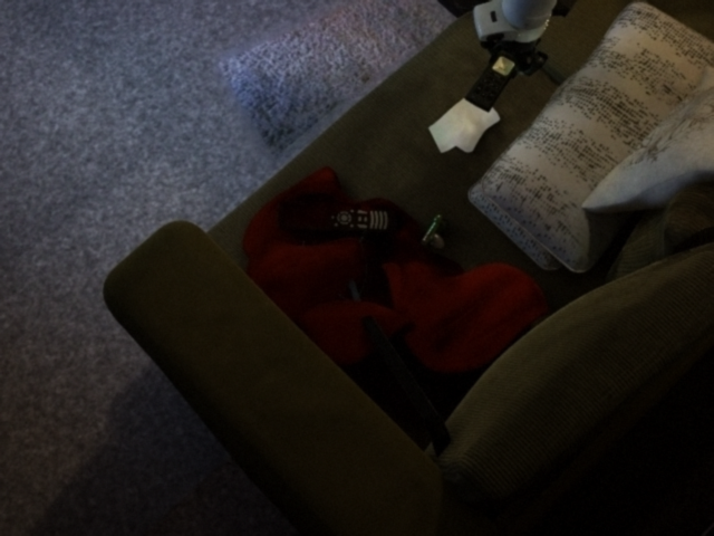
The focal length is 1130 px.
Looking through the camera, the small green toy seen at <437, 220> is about two hundred twenty-one centimetres away.
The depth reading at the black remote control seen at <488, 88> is two hundred sixteen centimetres.
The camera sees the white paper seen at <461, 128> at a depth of two hundred thirty-four centimetres.
